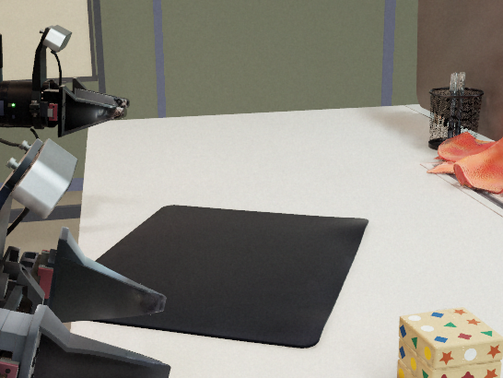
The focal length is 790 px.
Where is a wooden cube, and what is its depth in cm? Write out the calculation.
Pixel: (438, 350)
Endpoints: (399, 359), (501, 362)
Size in the image = √((501 - 399)² + (362 - 359)²) = 102 px
Actual size ≈ 7.8 cm
Distance from the camera = focal length × actual size / size in the image = 790 × 7.8 / 102 = 60.4 cm
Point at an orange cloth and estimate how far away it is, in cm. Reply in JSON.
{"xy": [487, 163], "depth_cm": 115.9}
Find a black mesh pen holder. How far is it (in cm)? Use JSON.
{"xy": [432, 143], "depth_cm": 141.2}
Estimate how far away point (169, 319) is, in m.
0.75
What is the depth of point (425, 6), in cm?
157.6
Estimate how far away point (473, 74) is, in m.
1.39
